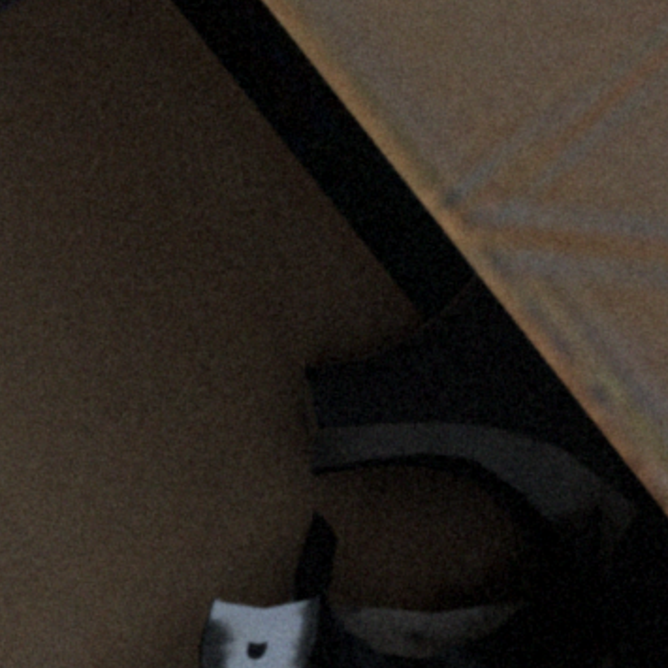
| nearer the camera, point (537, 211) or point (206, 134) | point (537, 211) |
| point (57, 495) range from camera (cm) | 30 |
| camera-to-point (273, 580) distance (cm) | 30 |
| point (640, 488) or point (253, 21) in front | point (640, 488) |
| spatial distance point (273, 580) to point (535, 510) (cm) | 4 |
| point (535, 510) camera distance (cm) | 32 |
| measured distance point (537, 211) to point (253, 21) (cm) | 17 |
